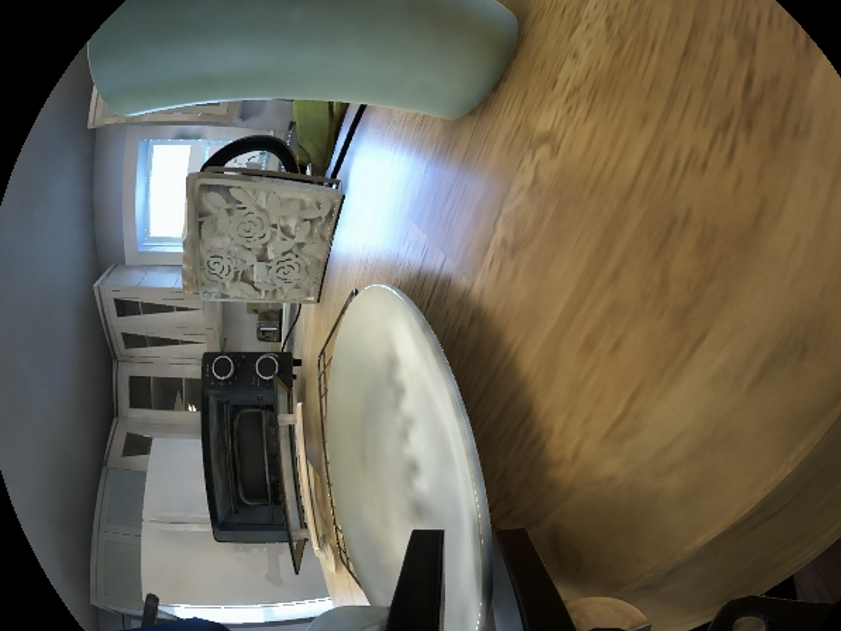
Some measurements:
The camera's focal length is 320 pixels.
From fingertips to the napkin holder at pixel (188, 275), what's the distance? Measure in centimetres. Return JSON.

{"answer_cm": 38.1}

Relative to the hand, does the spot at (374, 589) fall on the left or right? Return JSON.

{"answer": "left"}

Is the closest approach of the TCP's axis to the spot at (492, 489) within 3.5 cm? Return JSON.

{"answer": true}

